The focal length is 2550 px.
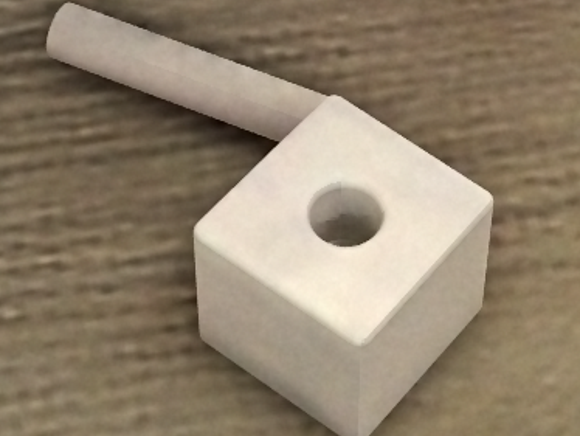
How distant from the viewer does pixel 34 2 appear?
1.303ft

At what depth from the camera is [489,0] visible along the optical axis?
0.397 m

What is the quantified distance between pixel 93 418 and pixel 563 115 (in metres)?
0.086

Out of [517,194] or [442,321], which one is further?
[517,194]

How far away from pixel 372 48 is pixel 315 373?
0.222 feet

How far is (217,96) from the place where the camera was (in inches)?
14.85

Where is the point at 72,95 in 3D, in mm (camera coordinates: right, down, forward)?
(-33, -19, 387)

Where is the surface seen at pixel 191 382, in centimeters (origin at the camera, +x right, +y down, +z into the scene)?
(-1.4, 2.3, 35.9)

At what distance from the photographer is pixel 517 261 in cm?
37.0

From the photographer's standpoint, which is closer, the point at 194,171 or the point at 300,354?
the point at 300,354

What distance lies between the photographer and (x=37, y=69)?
39.0 centimetres

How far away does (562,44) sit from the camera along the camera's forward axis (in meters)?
0.392

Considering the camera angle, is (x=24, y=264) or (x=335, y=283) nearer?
(x=335, y=283)

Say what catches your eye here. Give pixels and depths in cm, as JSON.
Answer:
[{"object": "light wooden block", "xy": [377, 224], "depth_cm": 34.6}, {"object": "wooden dowel", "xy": [89, 47], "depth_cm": 38.2}]

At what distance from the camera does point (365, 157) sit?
0.345m

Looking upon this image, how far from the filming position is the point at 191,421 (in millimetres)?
356

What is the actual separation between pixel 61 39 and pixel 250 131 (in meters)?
0.032

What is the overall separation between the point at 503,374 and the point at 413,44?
6.0cm
